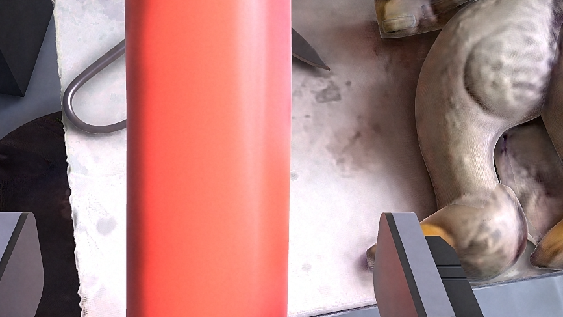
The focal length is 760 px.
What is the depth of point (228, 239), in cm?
16.3
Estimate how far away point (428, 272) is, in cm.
14.6
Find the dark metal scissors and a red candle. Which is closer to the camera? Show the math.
Dark metal scissors: pixel (69, 94), depth: about 37.0 cm
Red candle: pixel (236, 213), depth: about 16.3 cm
Compare the depths: 16.3 < 37.0
Closer to the camera: red candle
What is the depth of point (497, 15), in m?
0.333
